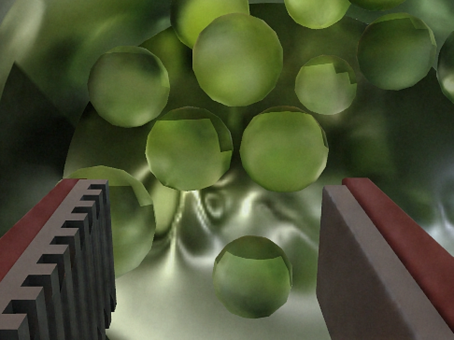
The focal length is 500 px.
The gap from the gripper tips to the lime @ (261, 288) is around 5.3 cm.
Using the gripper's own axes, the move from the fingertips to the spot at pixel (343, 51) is 4.0 cm right, 1.9 cm up and 9.3 cm forward.
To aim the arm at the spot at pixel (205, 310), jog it 0.2 cm left and 4.2 cm down.
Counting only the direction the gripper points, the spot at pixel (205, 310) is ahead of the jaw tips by 4.6 cm.
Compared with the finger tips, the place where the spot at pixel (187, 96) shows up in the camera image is higher.
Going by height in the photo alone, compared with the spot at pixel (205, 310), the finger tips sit higher.
